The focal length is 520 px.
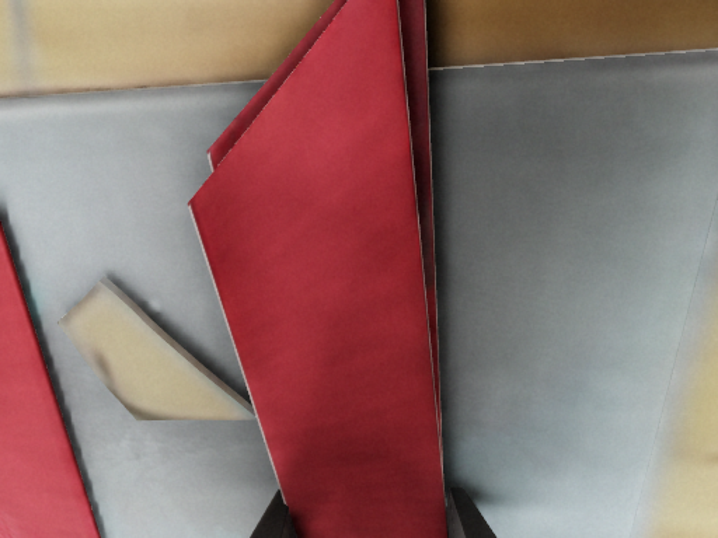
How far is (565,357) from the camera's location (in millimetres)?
104

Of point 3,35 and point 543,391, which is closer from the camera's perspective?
point 3,35

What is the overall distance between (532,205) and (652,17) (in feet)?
0.11

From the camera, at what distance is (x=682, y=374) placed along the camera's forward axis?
10.6cm

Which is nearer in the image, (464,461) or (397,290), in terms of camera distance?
(397,290)

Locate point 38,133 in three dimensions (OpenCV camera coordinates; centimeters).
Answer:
(-5.6, -2.4, 9.0)

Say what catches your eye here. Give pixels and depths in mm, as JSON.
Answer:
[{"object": "red strips", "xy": [334, 220], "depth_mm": 76}]

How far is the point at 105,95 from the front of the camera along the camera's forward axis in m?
0.09

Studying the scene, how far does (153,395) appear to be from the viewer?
0.11 meters

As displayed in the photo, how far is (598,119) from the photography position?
0.271 feet

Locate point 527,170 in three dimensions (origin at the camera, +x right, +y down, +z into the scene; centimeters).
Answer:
(2.9, -1.7, 8.7)

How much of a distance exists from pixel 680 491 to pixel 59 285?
0.478ft

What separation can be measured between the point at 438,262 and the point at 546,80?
35mm

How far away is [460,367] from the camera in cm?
10.7

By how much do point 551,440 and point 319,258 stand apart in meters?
0.07

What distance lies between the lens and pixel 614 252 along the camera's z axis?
9.3cm

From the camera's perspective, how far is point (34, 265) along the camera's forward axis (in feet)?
0.34

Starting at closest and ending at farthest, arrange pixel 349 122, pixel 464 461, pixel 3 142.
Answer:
pixel 349 122 → pixel 3 142 → pixel 464 461
